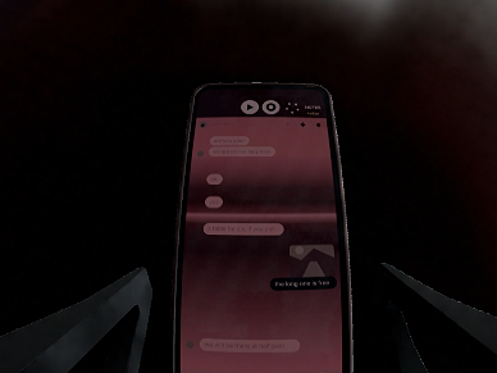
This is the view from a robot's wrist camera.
Along the tool axis, the spot at pixel (x=259, y=191) sits beyond the tool tip by 39 millimeters.
Relative to where the gripper currently aims, the spot at pixel (x=288, y=289) lies 11 millimeters right and 10 millimeters down.
In the end effector frame, the vertical misalignment between the approach axis and the spot at pixel (x=338, y=199) is 16 millimeters up.
The spot at pixel (x=338, y=199) lies ahead of the gripper tips, along the gripper axis, by 36 millimeters.
The lateral correction needed for the spot at pixel (x=338, y=199) is to the right.
